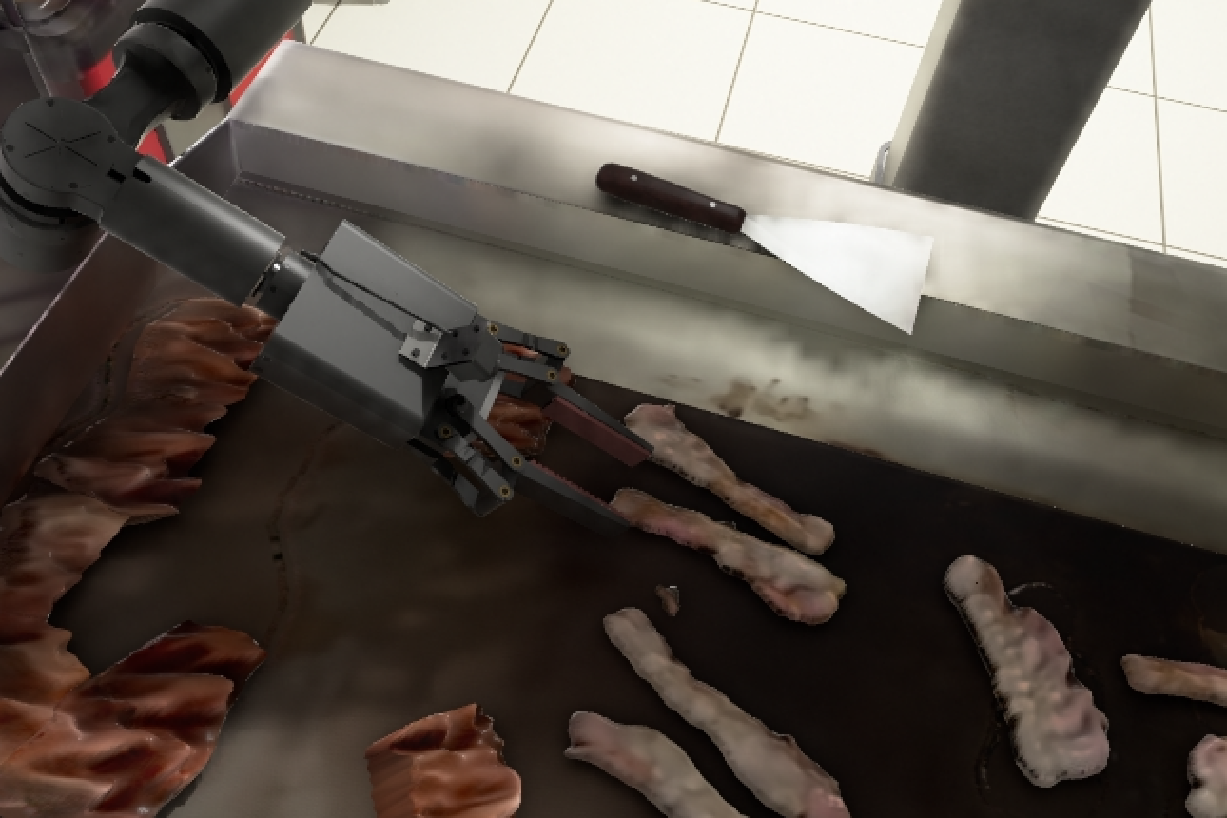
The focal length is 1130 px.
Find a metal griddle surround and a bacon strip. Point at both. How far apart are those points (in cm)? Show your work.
Metal griddle surround: at (54, 375), depth: about 70.1 cm
Bacon strip: at (704, 463), depth: about 71.8 cm
Difference across the image: about 40.9 cm
Depth difference = 71.8 - 70.1 = 1.7 cm
Total distance = sqrt(difference across the image^2 + depth difference^2) = sqrt(40.9^2 + 1.7^2) = 40.9 cm
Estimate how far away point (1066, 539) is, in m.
0.708
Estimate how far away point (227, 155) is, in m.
0.844
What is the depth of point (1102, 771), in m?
0.621
